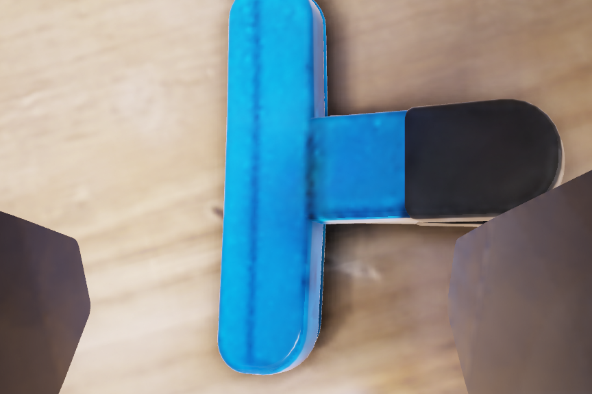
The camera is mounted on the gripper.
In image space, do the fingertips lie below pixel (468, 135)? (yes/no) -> yes
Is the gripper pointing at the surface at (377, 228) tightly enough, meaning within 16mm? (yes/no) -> no
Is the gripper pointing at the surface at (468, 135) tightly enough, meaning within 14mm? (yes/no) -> no
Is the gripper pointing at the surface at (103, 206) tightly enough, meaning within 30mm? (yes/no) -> no
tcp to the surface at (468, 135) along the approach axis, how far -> 39mm
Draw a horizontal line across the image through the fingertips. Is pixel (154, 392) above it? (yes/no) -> no
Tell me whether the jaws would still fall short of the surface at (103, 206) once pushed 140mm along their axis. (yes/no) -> no
